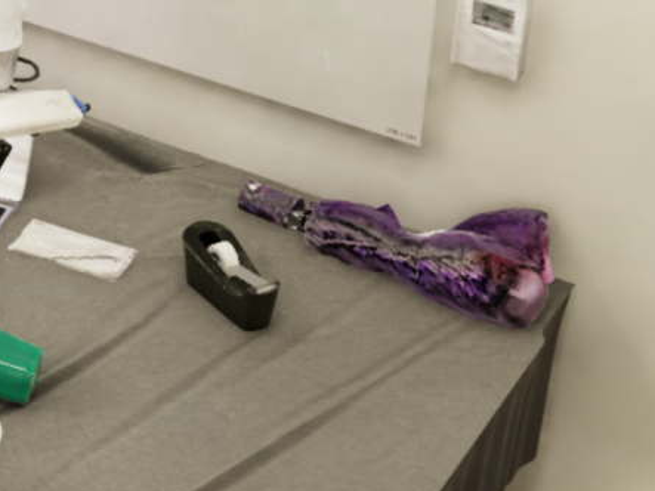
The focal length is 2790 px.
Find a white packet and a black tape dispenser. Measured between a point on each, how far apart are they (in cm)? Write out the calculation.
White packet: pixel (107, 268), depth ≈ 333.2 cm
Black tape dispenser: pixel (250, 292), depth ≈ 322.6 cm
Offset across the image ≈ 17.8 cm
Depth offset = 333.2 - 322.6 = 10.6 cm
Distance = sqrt(offset across the image^2 + depth offset^2) = sqrt(17.8^2 + 10.6^2) = 20.7 cm
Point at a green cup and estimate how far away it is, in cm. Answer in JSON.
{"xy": [12, 363], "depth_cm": 309.8}
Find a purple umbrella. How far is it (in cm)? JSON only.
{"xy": [499, 263], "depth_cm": 328.6}
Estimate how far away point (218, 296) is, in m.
3.29
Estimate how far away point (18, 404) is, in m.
3.14
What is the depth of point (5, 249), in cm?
335.8
